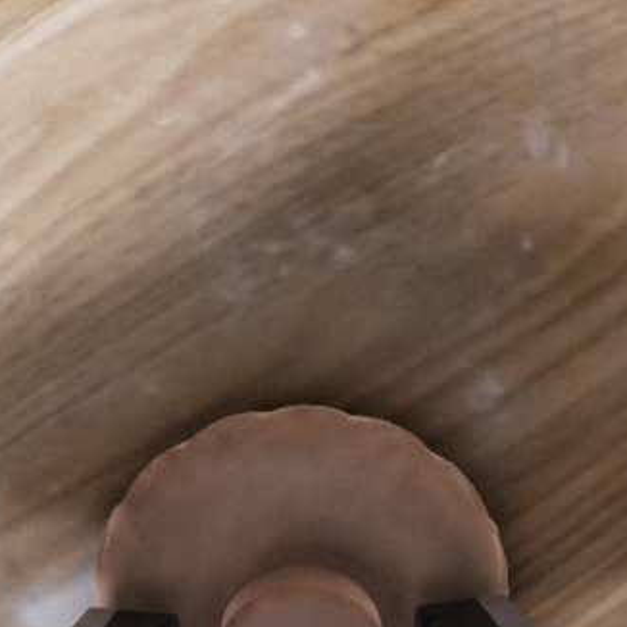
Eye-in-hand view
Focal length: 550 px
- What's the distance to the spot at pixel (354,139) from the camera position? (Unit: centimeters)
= 10.5
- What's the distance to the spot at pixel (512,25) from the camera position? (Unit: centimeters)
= 10.9
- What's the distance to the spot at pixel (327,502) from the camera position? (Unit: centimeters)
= 8.3
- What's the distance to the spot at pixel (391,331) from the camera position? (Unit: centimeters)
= 10.2
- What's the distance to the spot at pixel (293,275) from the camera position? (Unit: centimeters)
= 10.3
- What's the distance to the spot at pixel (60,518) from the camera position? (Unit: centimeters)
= 9.7
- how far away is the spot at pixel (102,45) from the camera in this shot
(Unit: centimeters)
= 10.6
